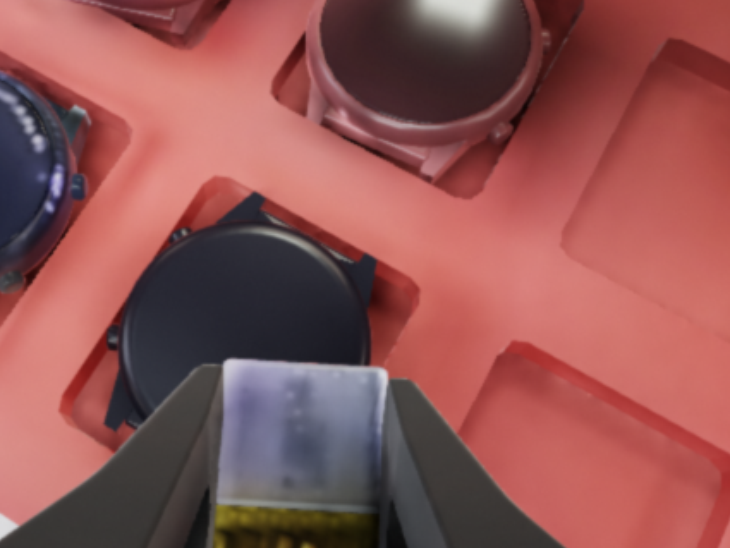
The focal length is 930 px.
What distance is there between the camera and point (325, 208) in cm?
18.8

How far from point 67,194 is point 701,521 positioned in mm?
138

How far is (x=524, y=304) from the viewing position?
0.186 meters

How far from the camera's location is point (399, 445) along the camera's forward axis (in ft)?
0.323

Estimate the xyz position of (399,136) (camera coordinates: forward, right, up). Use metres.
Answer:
(0.190, 0.007, 0.028)

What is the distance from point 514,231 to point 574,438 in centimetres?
4.3

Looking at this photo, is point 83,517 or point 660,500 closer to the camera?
point 83,517

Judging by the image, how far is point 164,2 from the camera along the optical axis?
19.5 cm

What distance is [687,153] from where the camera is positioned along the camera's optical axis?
0.208 m

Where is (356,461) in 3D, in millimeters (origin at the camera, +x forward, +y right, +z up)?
(117, -1, -23)

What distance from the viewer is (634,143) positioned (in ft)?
0.682

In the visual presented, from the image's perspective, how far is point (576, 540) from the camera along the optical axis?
0.599 ft

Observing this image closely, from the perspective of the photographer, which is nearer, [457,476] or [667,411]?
[457,476]

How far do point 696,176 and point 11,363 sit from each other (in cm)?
14.8

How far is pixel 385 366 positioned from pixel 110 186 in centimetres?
6.6

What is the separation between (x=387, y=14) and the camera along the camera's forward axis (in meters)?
0.196

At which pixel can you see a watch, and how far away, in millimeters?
(421, 59), 193 millimeters

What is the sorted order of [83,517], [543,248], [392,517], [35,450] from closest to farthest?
[83,517], [392,517], [35,450], [543,248]

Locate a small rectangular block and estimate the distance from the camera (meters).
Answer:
(272,454), 0.116 meters
